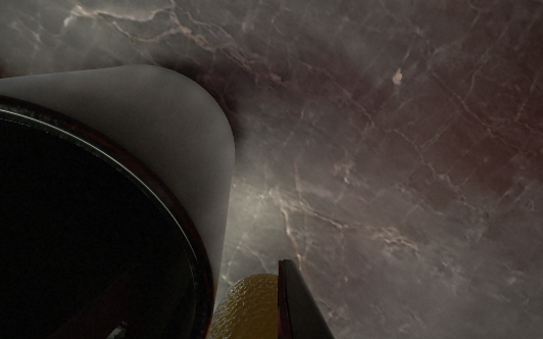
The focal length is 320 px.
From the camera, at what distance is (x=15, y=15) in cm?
13.1

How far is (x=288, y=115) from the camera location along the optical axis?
152 mm

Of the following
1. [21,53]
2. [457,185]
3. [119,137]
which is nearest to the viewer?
[119,137]

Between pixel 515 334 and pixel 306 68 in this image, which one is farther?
pixel 515 334

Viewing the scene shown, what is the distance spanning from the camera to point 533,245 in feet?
0.611

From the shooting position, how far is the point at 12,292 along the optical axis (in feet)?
0.330

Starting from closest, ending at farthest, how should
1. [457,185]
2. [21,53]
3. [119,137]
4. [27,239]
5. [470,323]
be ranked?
[119,137] < [27,239] < [21,53] < [457,185] < [470,323]

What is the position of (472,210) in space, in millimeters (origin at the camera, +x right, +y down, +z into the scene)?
(110, 23, 176)

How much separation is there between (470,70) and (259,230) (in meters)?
0.128

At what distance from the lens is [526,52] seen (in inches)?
5.80

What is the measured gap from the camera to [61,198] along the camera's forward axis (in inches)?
5.40

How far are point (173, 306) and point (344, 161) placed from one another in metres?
0.102

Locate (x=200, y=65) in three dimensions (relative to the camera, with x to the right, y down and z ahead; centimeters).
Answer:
(-3.1, -4.6, 14.2)

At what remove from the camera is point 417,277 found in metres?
0.190

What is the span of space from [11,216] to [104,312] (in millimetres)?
73

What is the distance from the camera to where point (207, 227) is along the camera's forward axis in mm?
68

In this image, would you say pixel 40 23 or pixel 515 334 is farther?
pixel 515 334

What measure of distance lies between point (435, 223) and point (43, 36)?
20.9 cm

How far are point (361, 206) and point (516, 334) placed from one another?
148 millimetres

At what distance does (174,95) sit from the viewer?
0.337 feet

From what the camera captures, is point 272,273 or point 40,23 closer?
point 40,23

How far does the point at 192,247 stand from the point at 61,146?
0.113 meters

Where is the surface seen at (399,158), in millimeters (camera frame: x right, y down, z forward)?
(65, -5, 163)
